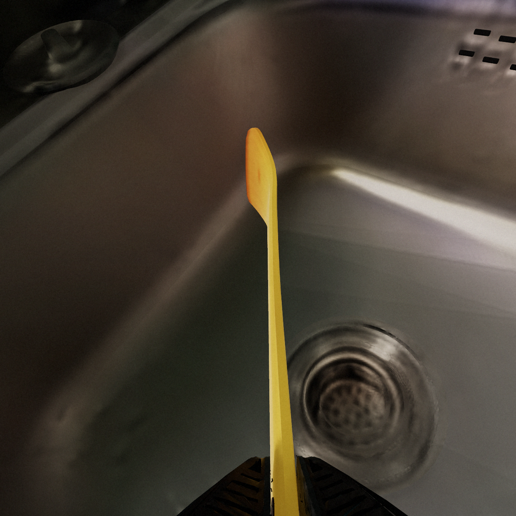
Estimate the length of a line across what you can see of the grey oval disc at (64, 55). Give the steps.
Physical size ≈ 7.6 cm
Endpoints: (3, 72), (119, 41)
Size in the image = √((119 - 3)² + (72 - 41)²) = 120 px
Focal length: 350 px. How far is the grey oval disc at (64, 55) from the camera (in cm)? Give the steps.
Distance = focal length × physical size / size in the image = 350 × 7.6 / 120 = 22.2 cm
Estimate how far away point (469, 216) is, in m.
0.291
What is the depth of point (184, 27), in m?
0.230
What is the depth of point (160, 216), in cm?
27.1
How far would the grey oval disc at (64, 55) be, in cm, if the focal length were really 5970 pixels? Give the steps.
Distance = focal length × physical size / size in the image = 5970 × 7.6 / 120 = 378.1 cm
